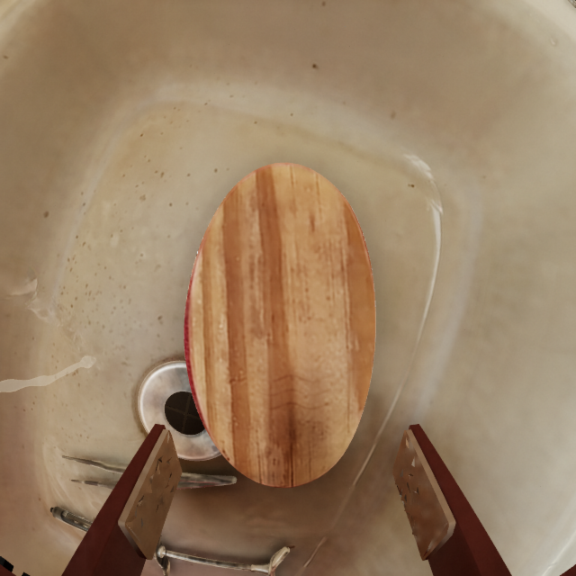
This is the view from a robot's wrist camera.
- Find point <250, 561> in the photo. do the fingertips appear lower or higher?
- Higher
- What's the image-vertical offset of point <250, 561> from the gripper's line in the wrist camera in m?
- Down 0.131 m
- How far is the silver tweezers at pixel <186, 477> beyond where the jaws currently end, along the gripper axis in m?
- 0.032 m
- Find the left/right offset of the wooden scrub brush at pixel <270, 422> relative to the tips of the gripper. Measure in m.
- Left 0.006 m
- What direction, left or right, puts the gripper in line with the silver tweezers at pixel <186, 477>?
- Left
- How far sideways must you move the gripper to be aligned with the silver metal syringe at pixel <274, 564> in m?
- Left 0.008 m
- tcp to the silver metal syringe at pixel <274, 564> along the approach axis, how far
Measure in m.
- 0.007 m
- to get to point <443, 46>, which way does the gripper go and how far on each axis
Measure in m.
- Right 0.068 m; up 0.157 m; forward 0.042 m
